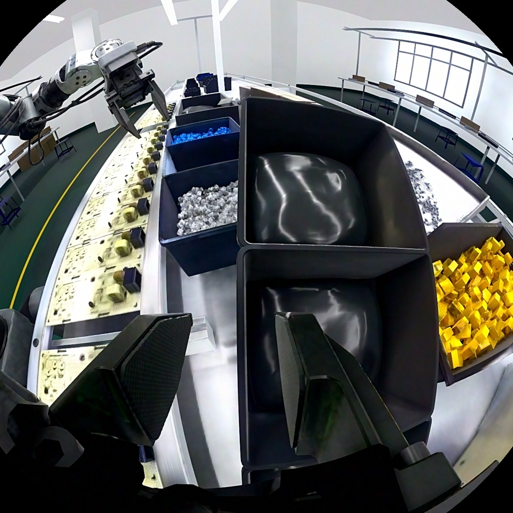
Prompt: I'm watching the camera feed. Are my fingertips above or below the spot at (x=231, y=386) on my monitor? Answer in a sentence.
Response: The fingertips appear above the spot at (x=231, y=386) in the picture.

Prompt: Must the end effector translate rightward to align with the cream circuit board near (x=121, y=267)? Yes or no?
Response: no

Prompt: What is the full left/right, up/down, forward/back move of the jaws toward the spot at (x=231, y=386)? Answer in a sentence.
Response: My fingers reach the spot at (x=231, y=386) once I move 1.7 centimeters left, 12.6 centimeters down and 8.9 centimeters forward.

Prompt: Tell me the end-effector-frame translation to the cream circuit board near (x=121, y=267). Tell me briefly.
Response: It's 14.9 centimeters left, 1.2 centimeters down and 13.8 centimeters forward.

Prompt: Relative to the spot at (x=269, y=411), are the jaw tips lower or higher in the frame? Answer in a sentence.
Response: The jaw tips are higher in the frame.

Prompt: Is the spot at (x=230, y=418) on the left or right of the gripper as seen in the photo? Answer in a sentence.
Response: The lateral correction needed for the spot at (x=230, y=418) is to the left.

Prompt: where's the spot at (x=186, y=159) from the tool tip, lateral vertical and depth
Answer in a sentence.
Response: In the end effector's own frame, reaching the spot at (x=186, y=159) takes a move of 10.6 centimeters left, 13.9 centimeters up and 26.7 centimeters forward.

